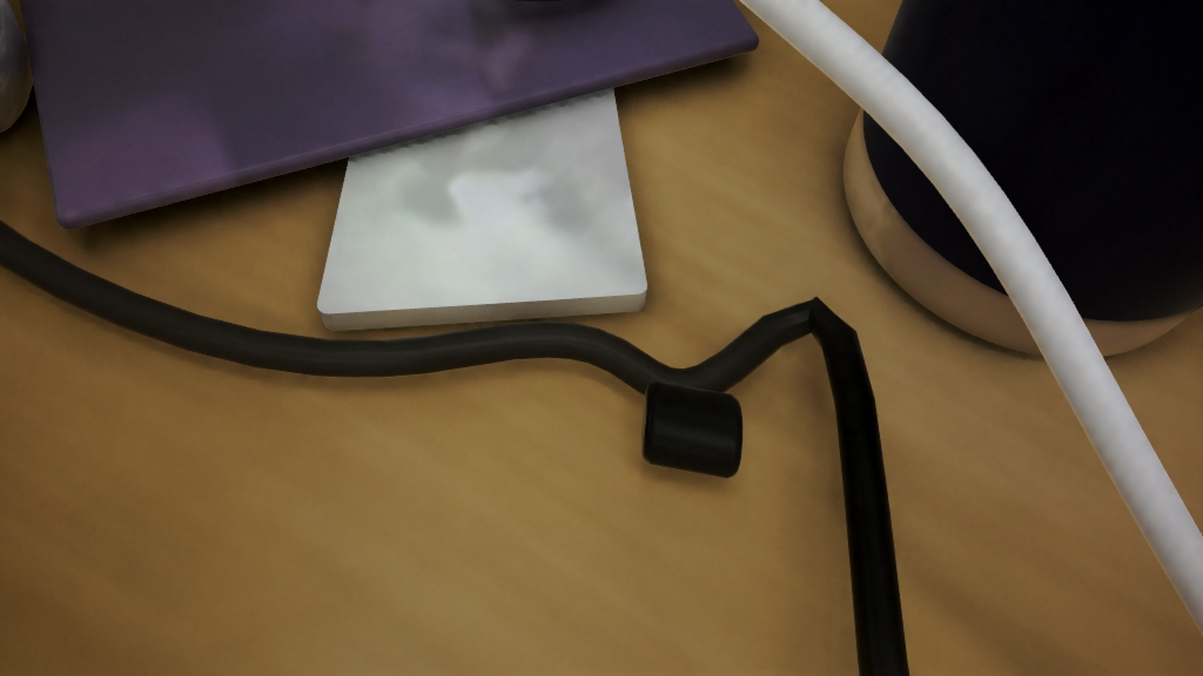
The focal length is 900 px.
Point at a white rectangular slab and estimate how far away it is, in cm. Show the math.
Location: (445, 216)
Edges: (329, 250), (632, 198)
Size in pixels = √((632 - 329)² + (250 - 198)²) = 307 px
True size ≈ 5.7 cm
Depth = focal length · true size / size in pixels = 900 · 5.7 / 307 = 16.7 cm
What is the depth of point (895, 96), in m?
0.09
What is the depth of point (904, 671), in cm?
11.5
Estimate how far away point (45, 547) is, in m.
0.14
